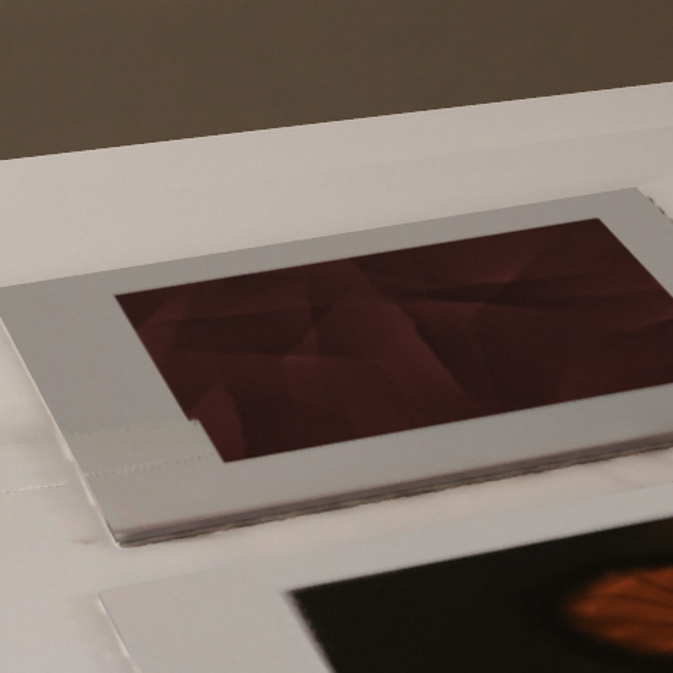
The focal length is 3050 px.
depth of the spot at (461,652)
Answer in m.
1.054

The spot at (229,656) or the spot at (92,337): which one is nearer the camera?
spot at (229,656)

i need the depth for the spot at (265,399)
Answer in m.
1.204

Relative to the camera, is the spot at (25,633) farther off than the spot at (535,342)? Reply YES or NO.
NO

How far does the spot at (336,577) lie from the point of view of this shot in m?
1.094

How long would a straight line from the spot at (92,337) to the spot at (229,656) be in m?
0.234

